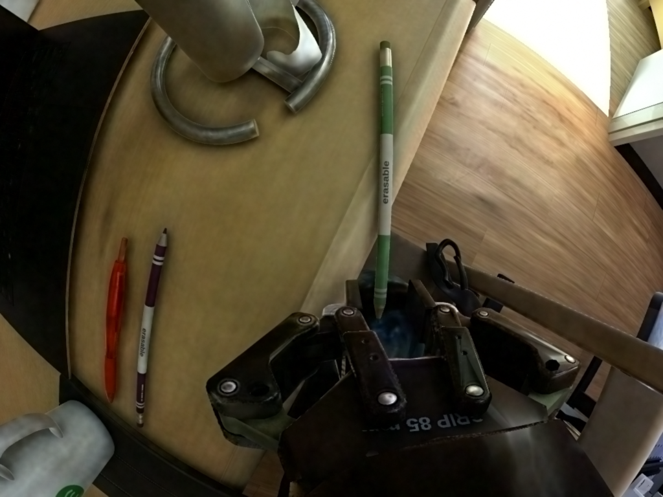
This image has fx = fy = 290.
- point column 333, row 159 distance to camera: 17 cm
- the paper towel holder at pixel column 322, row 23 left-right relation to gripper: left
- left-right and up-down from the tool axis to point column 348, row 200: left: 2 cm, up: 5 cm
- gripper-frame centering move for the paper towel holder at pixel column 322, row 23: left: 4 cm, up: 17 cm
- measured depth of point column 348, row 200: 17 cm
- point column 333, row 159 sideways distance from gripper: left: 3 cm
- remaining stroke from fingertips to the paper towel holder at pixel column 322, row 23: 3 cm
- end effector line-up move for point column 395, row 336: right: 2 cm, down: 5 cm
